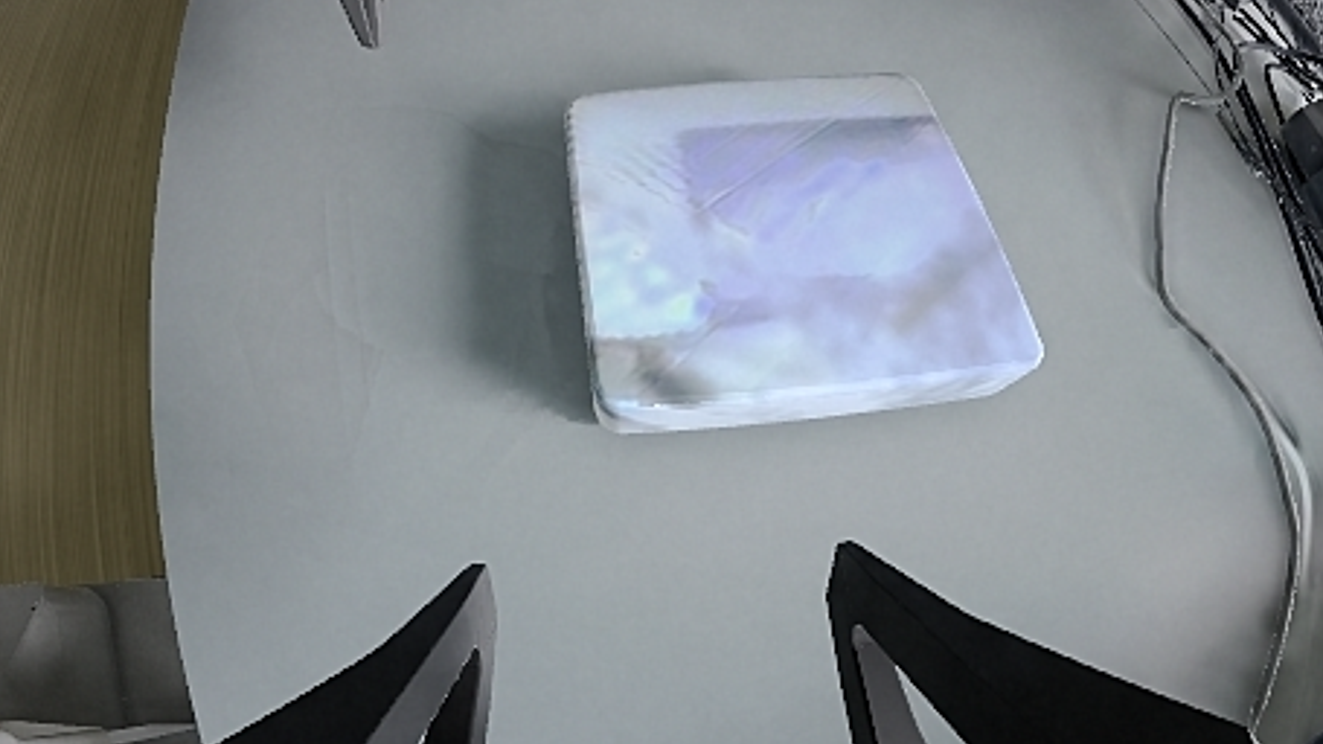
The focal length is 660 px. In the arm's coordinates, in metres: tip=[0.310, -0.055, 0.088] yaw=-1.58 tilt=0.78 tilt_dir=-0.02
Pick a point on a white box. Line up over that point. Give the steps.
White box: at (803, 283)
Where the gripper would land: (645, 585)
Offset right in the image ≈ 0.049 m
Offset up in the image ≈ 0.084 m
Image right, in the arm's axes = (cos(yaw), sin(yaw)) = (cos(-1.58), sin(-1.58)) = (-0.009, -1.000)
Image up, in the arm's axes = (-sin(yaw), cos(yaw)) = (1.000, -0.009)
Move = offset right · image right + offset up · image up = 0.049 · (-0.009, -1.000) + 0.084 · (1.000, -0.009) = (0.084, -0.050) m
New position = tip + move = (0.310, -0.055) + (0.084, -0.050) = (0.394, -0.105) m
Distance to move = √(0.084² + (-0.050)²) = 0.098 m
Lined up before moving (within 0.02 m)? 0.098 ≥ 0.02, so no
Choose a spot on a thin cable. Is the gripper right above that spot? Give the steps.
Thin cable: at (1260, 170)
Where the gripper would land: (645, 585)
Offset right in the image ≈ 0.373 m
Offset up in the image ≈ 0.170 m
Image right, in the arm's axes = (cos(yaw), sin(yaw)) = (cos(-1.58), sin(-1.58)) = (-0.009, -1.000)
Image up, in the arm's axes = (-sin(yaw), cos(yaw)) = (1.000, -0.009)
Move = offset right · image right + offset up · image up = 0.373 · (-0.009, -1.000) + 0.170 · (1.000, -0.009) = (0.167, -0.375) m
New position = tip + move = (0.310, -0.055) + (0.167, -0.375) = (0.477, -0.430) m
Distance to move = √(0.167² + (-0.375)²) = 0.411 m
Lined up (within 0.02 m)? 0.411 ≥ 0.02, so no
